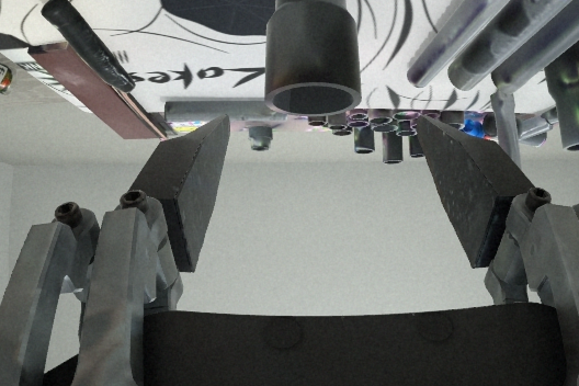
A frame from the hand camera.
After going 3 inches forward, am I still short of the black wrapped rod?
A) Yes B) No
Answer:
A) Yes
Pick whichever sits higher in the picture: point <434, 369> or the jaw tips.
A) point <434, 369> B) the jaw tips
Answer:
B) the jaw tips
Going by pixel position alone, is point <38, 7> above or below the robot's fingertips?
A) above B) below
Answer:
A) above
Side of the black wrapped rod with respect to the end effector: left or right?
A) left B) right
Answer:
A) left
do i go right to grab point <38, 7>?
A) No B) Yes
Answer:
A) No
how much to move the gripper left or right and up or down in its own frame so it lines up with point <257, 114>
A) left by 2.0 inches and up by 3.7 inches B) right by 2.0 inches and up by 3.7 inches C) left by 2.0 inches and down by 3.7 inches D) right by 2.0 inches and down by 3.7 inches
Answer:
C) left by 2.0 inches and down by 3.7 inches
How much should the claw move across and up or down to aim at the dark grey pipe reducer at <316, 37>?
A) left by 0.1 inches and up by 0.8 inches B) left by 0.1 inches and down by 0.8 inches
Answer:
A) left by 0.1 inches and up by 0.8 inches
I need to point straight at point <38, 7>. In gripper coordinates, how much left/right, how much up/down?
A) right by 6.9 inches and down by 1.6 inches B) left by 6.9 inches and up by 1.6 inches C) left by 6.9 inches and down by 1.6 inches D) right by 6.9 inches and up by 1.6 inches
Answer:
B) left by 6.9 inches and up by 1.6 inches
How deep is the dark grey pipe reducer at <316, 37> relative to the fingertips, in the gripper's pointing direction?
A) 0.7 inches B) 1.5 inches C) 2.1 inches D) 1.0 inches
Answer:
B) 1.5 inches
